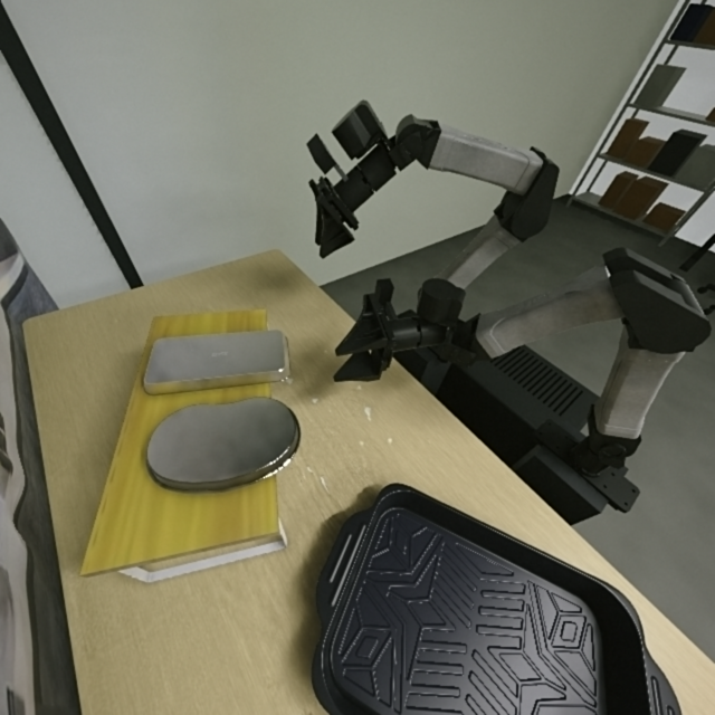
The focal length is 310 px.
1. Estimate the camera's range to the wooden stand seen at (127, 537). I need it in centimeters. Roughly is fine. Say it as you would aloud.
thirty-five centimetres
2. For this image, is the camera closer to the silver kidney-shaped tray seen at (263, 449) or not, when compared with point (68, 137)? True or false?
true
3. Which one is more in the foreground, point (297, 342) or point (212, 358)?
point (212, 358)
